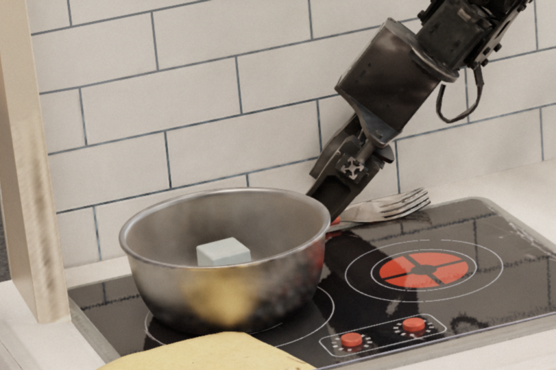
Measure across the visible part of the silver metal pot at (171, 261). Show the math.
True size ≈ 10.8 cm
Opposite edges: (129, 265), (324, 255)
Size in pixels = √((324 - 129)² + (265 - 255)²) = 195 px
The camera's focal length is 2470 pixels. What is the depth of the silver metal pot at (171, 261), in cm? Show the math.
Depth = focal length · true size / size in pixels = 2470 · 10.8 / 195 = 136.8 cm
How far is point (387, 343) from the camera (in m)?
1.332
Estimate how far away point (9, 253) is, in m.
1.469
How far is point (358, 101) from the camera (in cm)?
144.7
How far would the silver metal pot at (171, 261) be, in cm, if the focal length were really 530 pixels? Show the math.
Depth = focal length · true size / size in pixels = 530 · 10.8 / 195 = 29.4 cm
